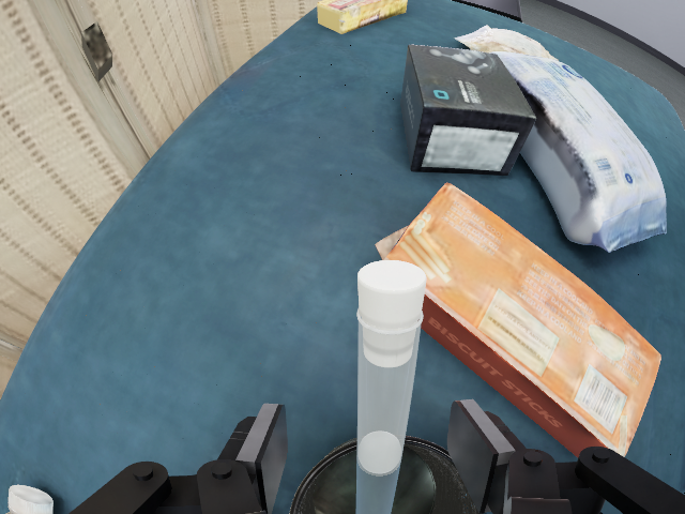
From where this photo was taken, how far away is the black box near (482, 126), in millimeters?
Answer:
Measured from the camera, the black box near (482, 126) is 267 millimeters away.
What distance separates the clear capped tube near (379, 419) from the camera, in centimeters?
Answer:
From the viewpoint of this photo, the clear capped tube near (379, 419) is 10.8 centimeters away.
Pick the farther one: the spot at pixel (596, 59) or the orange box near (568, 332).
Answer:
When the spot at pixel (596, 59) and the orange box near (568, 332) are compared by camera distance, the farther is the spot at pixel (596, 59).
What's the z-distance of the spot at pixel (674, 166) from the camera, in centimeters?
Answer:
Measured from the camera, the spot at pixel (674, 166) is 34.6 centimeters away.
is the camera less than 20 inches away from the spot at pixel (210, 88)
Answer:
no
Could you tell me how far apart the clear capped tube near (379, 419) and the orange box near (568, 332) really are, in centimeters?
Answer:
In the real scene, the clear capped tube near (379, 419) and the orange box near (568, 332) are separated by 16.3 centimeters, point to point.
